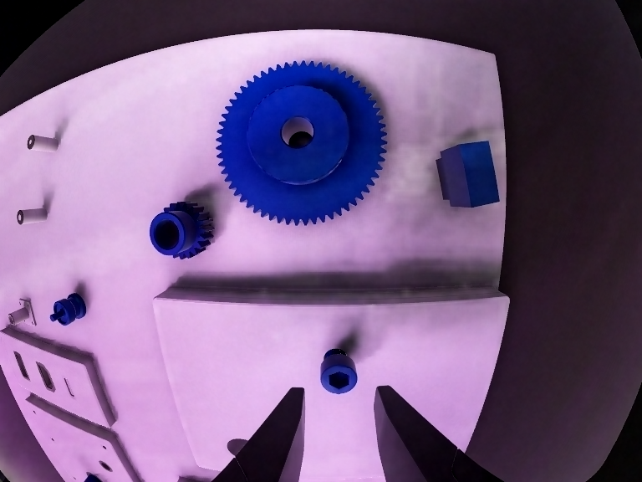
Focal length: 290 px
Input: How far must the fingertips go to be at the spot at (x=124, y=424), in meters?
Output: around 0.157 meters
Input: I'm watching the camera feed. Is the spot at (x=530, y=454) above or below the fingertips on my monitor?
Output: below
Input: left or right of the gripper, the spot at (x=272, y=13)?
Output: left
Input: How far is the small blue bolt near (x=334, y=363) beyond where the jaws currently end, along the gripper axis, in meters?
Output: around 0.012 meters
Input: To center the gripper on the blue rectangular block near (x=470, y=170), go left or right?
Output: right
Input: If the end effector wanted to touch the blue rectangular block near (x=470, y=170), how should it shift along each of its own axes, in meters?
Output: 0.042 meters to the right / 0.070 meters up / 0.018 meters forward
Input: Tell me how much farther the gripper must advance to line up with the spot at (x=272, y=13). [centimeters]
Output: around 5.7 centimeters
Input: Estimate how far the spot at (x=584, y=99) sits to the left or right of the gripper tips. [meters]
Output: 0.154 meters to the right
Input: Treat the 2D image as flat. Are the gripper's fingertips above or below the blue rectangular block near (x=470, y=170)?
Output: below
